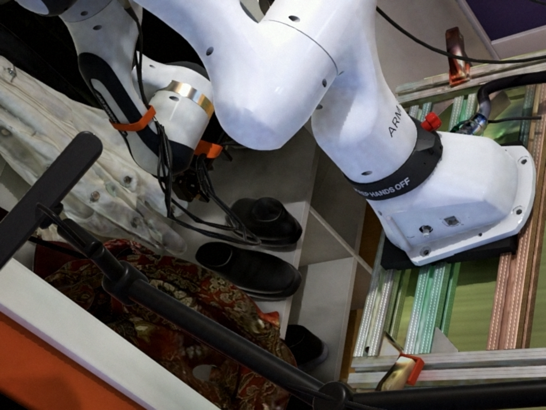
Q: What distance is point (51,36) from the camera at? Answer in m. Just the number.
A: 1.96
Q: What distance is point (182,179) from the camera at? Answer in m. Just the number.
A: 1.72
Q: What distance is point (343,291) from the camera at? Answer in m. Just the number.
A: 2.21
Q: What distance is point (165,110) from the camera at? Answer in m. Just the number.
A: 1.51
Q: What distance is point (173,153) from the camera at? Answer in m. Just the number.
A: 1.49
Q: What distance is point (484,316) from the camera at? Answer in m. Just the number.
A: 1.27
